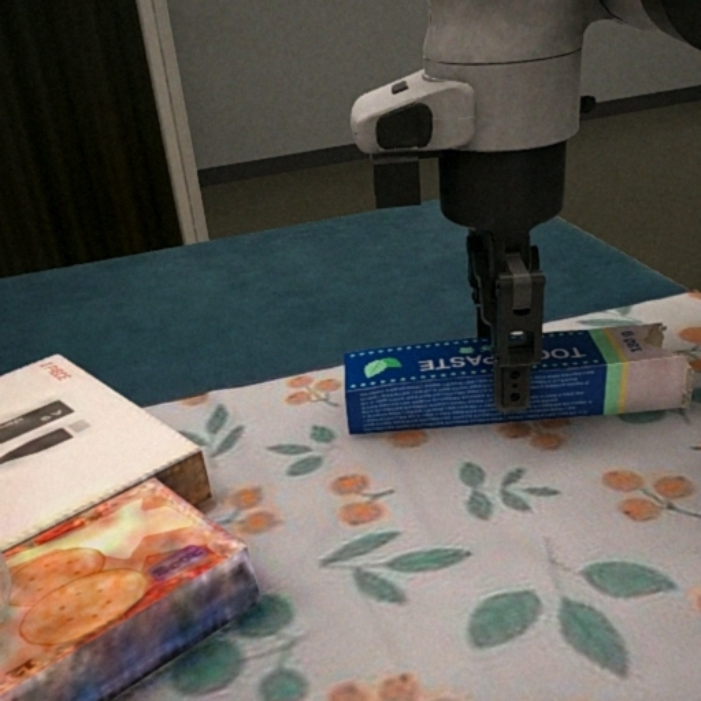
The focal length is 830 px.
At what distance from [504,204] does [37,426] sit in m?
0.322

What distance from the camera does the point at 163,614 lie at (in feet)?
1.269

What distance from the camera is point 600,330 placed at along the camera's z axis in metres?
0.569

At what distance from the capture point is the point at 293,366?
0.654 meters

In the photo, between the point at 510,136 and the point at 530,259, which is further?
the point at 530,259

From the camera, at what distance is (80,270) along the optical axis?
0.897 meters

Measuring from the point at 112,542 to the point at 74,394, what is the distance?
17.2 cm

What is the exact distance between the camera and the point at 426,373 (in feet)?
1.776

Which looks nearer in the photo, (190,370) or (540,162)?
(540,162)

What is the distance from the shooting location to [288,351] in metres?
0.679

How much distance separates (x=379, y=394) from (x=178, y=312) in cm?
29.8

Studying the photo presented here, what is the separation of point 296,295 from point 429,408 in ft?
0.895

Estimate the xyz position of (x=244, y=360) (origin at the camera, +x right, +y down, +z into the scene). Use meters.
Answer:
(-0.085, 0.008, 0.671)

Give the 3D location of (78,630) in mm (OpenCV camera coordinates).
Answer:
(-121, 124, 371)

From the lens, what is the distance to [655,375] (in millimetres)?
534

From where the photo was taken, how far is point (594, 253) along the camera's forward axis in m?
0.804

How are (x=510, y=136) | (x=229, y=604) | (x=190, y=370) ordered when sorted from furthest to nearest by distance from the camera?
(x=190, y=370)
(x=510, y=136)
(x=229, y=604)
